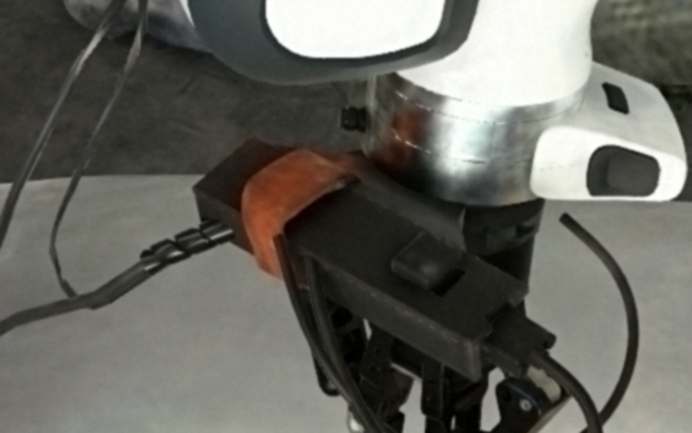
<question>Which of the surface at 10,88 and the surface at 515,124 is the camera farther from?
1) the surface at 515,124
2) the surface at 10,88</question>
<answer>2</answer>
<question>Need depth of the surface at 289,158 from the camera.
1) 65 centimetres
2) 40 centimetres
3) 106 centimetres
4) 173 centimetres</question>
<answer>3</answer>
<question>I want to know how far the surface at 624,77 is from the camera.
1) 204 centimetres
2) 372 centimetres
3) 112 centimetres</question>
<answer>3</answer>
